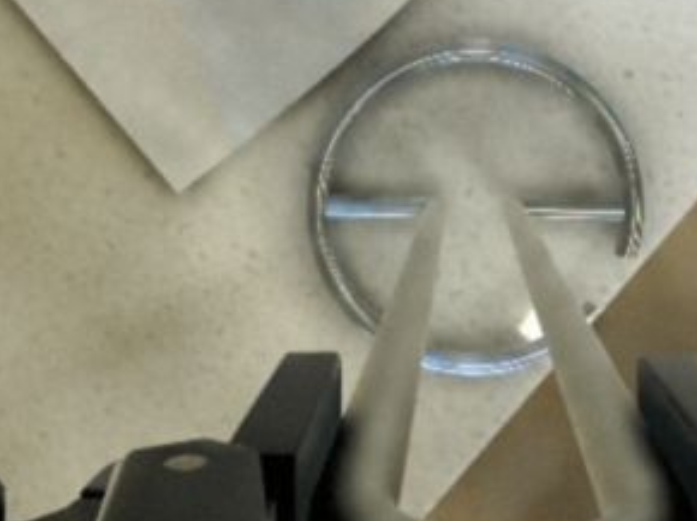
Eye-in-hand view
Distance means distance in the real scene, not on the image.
| point <366, 318> to point <539, 258> dist | 0.168 meters |
| larger camera distance point <296, 361> or point <231, 18> | point <231, 18> |
| depth at point <539, 258> | 0.225 meters |
| point <609, 409>-point <169, 22> closer to camera | point <609, 409> |
| lens-to-point <366, 318> distance | 0.386 meters |
| point <337, 22> distance from point <609, 409> | 0.296 meters |
| point <337, 22> camera range | 0.381 meters |
